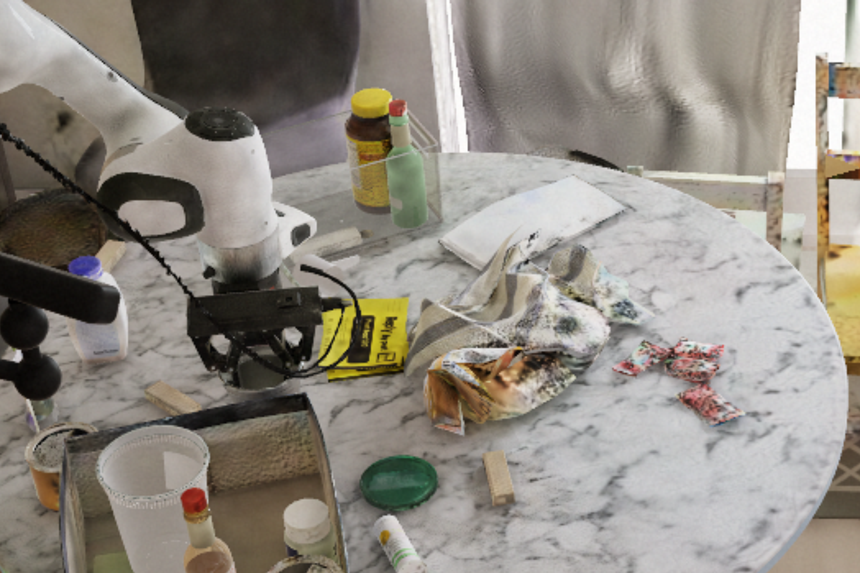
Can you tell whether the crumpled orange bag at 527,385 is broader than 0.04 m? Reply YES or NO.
YES

